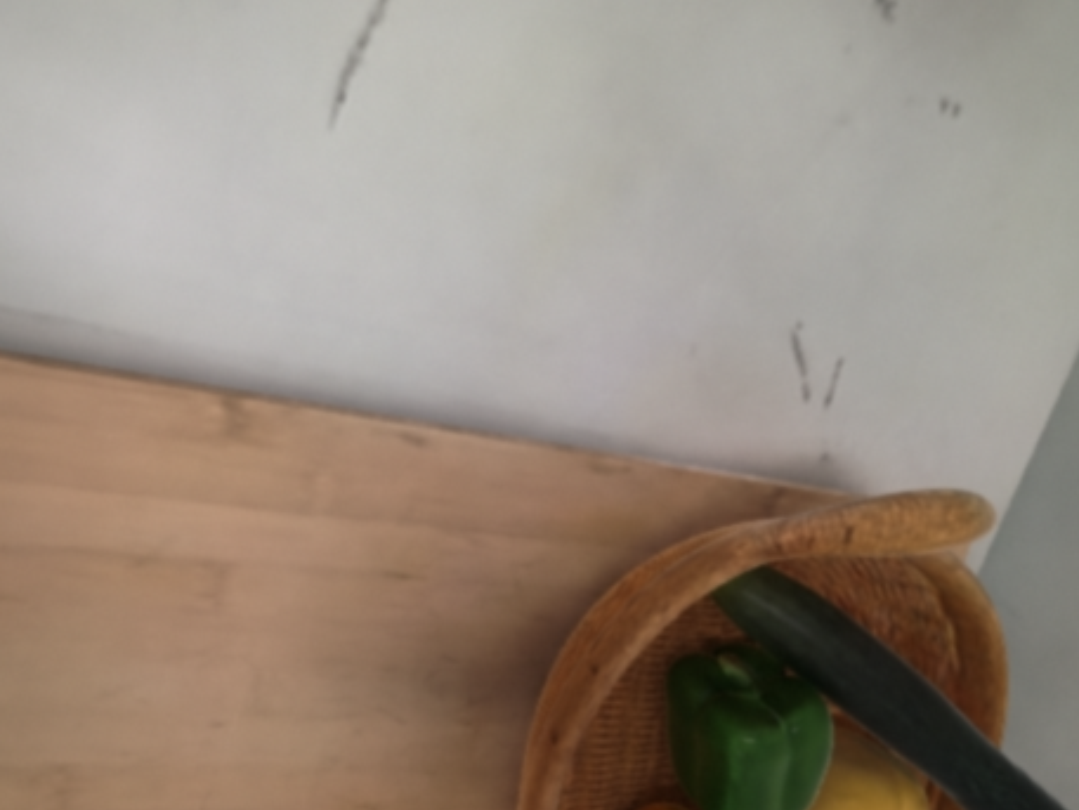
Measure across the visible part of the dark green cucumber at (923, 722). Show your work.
Physical size ≈ 3.6 cm
Endpoints: (897, 755), (946, 696)
Size in the image = √((946 - 897)² + (755 - 696)²) = 77 px
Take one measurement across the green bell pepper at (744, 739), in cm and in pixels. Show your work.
Physical size ≈ 8.1 cm
Endpoints: (671, 754), (830, 722)
Size in the image = √((830 - 671)² + (754 - 722)²) = 162 px
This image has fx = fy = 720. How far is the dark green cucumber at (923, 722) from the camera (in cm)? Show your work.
Depth = focal length · physical size / size in the image = 720 · 3.6 / 77 = 33.7 cm
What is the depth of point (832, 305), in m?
0.388
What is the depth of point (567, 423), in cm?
35.6
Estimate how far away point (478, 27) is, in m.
0.298
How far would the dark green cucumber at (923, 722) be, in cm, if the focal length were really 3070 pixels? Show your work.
Depth = focal length · physical size / size in the image = 3070 · 3.6 / 77 = 143.5 cm
